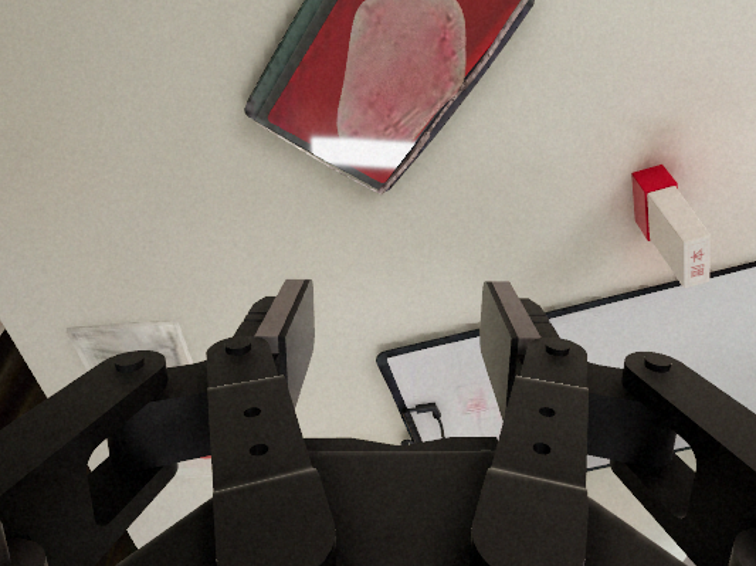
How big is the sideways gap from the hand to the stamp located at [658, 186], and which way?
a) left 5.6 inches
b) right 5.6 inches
b
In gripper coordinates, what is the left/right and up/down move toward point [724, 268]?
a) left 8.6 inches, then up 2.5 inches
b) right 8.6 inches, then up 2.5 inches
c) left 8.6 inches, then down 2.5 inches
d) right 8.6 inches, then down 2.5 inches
d
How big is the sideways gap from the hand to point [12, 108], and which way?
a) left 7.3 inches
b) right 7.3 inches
a
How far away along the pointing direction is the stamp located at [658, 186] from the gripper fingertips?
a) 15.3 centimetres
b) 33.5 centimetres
a
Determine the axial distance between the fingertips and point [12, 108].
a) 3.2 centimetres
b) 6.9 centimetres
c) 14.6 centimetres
c
